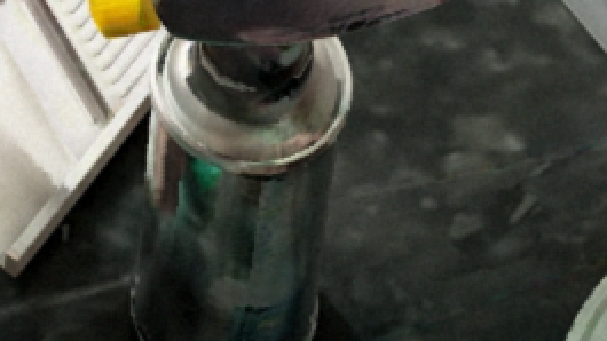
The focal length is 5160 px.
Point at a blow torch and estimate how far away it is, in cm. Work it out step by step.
Position in the image: (243, 232)
Edge pixels: (144, 199), (327, 213)
Size in the image = sqrt((327 - 144)^2 + (213 - 199)^2) = 184 px
Physical size: about 6.9 cm
Depth = focal length * physical size / size in the image = 5160 * 6.9 / 184 = 193.5 cm
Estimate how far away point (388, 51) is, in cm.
210.4
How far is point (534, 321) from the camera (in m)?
2.041
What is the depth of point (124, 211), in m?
2.060
